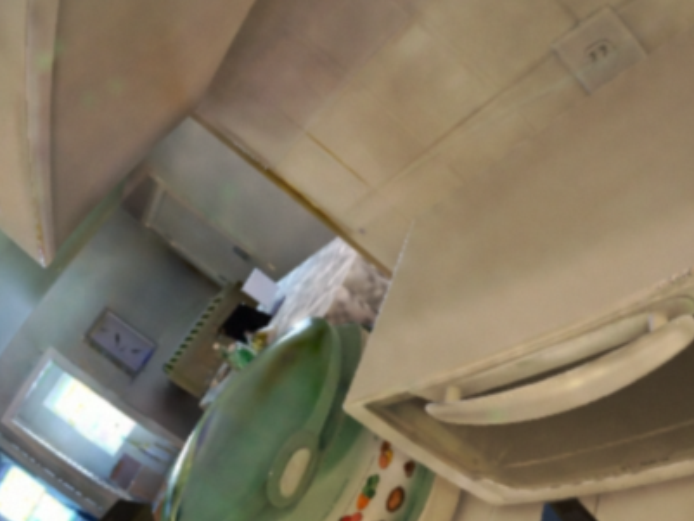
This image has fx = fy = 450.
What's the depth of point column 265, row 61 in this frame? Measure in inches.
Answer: Approx. 20 in
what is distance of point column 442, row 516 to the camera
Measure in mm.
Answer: Approx. 386 mm
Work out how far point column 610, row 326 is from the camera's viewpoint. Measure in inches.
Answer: Approx. 7 in
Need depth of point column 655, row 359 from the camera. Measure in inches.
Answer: Approx. 6 in
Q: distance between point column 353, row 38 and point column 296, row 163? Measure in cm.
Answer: Approx. 21 cm
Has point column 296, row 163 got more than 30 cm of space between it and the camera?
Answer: Yes
